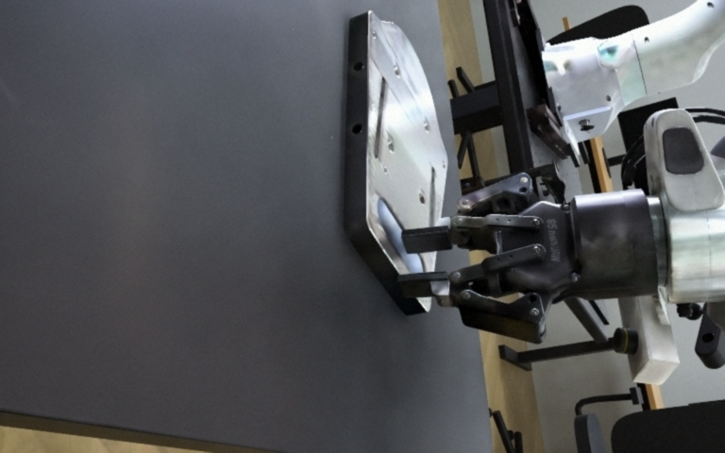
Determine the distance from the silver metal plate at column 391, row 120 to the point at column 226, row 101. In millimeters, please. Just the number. 217
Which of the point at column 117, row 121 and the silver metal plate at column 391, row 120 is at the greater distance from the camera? silver metal plate at column 391, row 120
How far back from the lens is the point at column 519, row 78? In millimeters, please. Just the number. 1048
